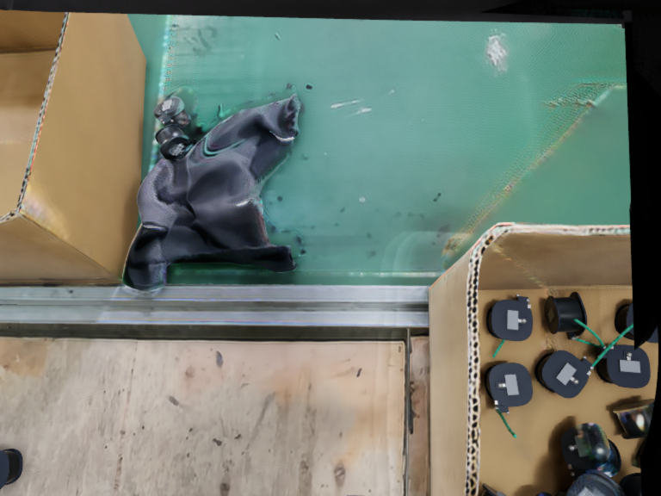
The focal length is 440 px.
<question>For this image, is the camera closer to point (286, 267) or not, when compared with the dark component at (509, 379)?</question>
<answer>nope</answer>
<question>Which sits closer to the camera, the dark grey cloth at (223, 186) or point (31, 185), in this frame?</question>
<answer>point (31, 185)</answer>
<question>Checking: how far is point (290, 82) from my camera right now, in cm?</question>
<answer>53</answer>
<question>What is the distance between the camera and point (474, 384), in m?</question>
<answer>0.24</answer>
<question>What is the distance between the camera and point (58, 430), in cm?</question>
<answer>42</answer>
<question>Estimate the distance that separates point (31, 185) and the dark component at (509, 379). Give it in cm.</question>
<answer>40</answer>
